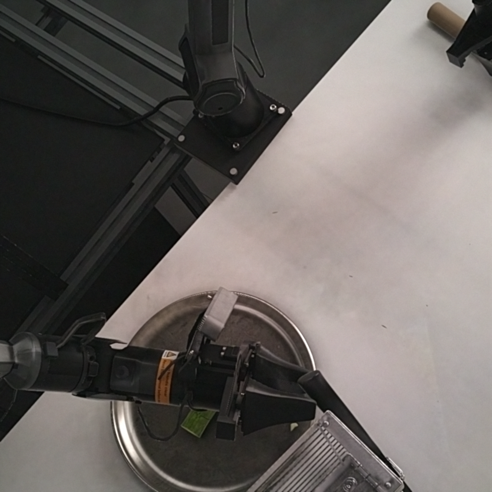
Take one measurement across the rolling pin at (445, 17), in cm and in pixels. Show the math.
Actual span ≈ 2.6 cm
Edges: (439, 27), (451, 10)
Span in the image = √((451 - 439)² + (27 - 10)²) = 21 px
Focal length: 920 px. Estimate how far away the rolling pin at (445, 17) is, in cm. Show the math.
Distance from the camera = focal length × actual span / span in the image = 920 × 2.6 / 21 = 113.9 cm
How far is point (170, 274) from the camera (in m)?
1.20
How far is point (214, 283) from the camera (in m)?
1.18
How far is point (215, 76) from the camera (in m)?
1.06
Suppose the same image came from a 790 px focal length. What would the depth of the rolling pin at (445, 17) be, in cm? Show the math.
Distance from the camera = focal length × actual span / span in the image = 790 × 2.6 / 21 = 97.8 cm
